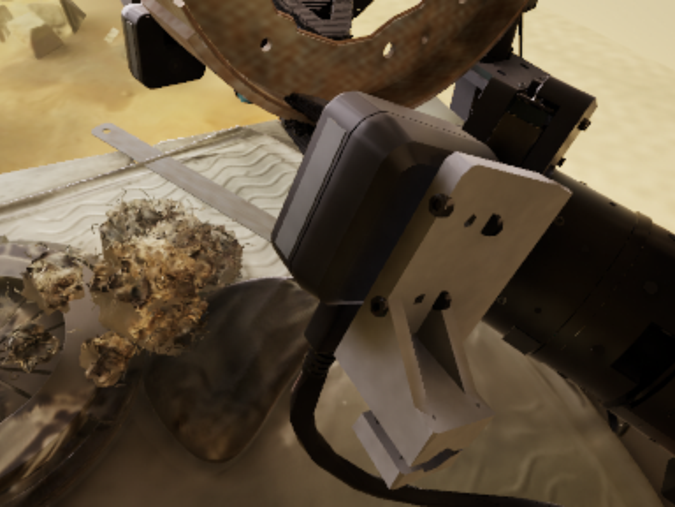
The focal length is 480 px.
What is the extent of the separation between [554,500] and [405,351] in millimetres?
266

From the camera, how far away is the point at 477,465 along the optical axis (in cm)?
30.4

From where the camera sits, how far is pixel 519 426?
32.3 cm

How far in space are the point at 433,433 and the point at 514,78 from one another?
0.617 meters

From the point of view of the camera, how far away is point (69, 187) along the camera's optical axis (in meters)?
0.463

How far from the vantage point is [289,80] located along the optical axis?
200 mm

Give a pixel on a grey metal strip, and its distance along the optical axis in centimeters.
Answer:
[241,212], 45.1 centimeters

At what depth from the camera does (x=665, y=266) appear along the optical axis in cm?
13.5

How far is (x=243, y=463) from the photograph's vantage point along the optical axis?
0.974 ft

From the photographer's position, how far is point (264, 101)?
17.7 cm

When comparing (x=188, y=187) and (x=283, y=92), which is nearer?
(x=283, y=92)

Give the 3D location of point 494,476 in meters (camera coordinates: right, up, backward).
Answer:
(0.098, -0.138, -0.300)

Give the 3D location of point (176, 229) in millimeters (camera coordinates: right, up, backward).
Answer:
(-115, 17, -337)

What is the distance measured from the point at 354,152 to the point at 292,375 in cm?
27.0

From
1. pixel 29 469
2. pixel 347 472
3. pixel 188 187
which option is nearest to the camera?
pixel 347 472

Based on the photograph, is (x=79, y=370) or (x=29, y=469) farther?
(x=79, y=370)

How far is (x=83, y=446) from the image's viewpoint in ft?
0.948

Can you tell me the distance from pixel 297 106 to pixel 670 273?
0.443 feet
